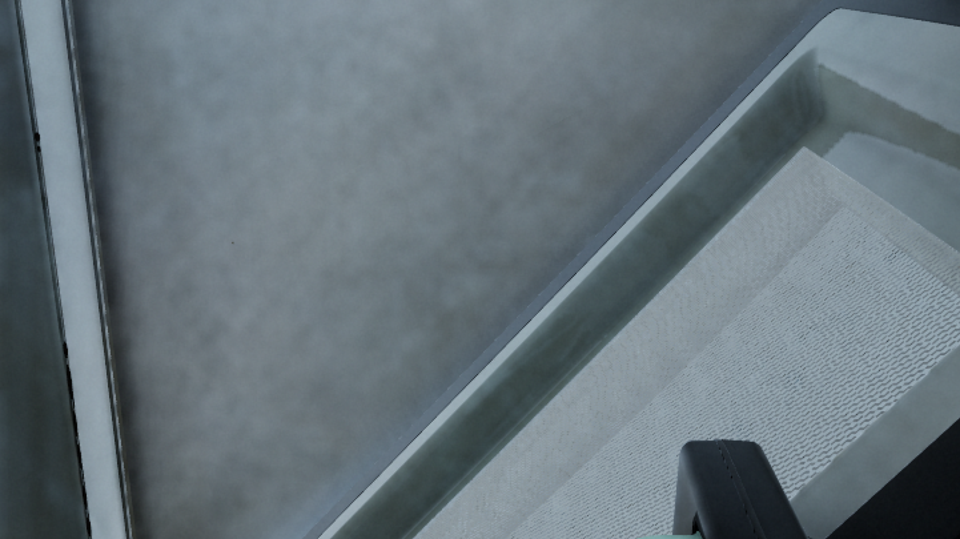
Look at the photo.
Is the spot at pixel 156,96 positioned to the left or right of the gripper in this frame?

Hmm, left.

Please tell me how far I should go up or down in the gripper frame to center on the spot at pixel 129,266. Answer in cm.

It's 3.2 centimeters down in the gripper's frame.

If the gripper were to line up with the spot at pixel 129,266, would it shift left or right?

Looks like left.

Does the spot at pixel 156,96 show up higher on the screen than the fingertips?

Yes.

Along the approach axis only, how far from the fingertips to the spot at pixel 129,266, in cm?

Something like 27.8 centimeters.

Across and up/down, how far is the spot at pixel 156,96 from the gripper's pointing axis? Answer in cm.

It's 16.9 centimeters left and 3.5 centimeters up.

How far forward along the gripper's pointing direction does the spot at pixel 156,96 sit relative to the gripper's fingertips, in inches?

10.9 inches forward.

